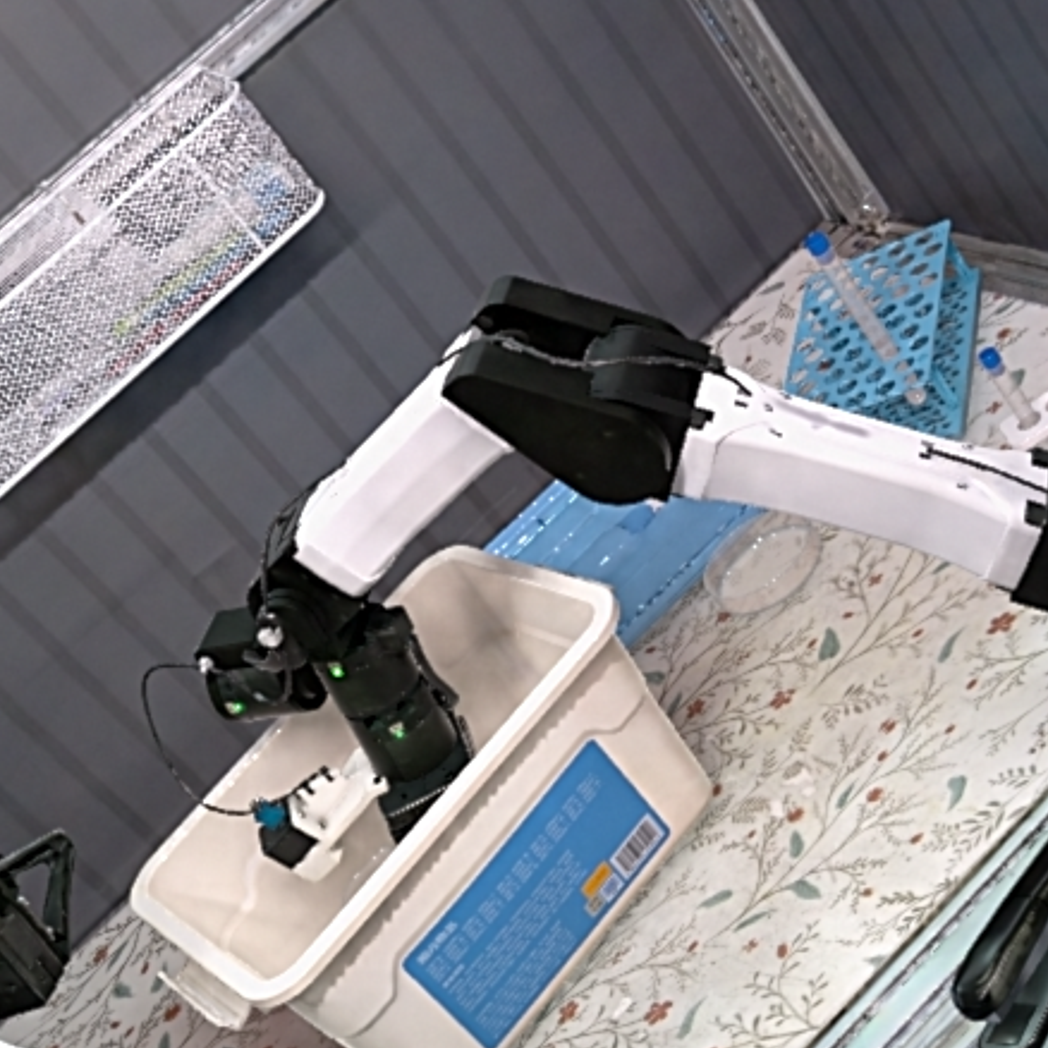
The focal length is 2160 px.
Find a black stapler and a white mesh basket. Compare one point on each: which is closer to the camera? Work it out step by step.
Black stapler: at (1001, 986), depth ≈ 109.4 cm
White mesh basket: at (58, 386), depth ≈ 153.5 cm
Depths: 109.4 < 153.5
Closer to the camera: black stapler
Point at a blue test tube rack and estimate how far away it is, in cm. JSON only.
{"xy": [929, 295], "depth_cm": 160.0}
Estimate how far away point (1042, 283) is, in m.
1.678
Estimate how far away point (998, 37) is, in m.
1.539
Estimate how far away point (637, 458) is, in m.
1.136
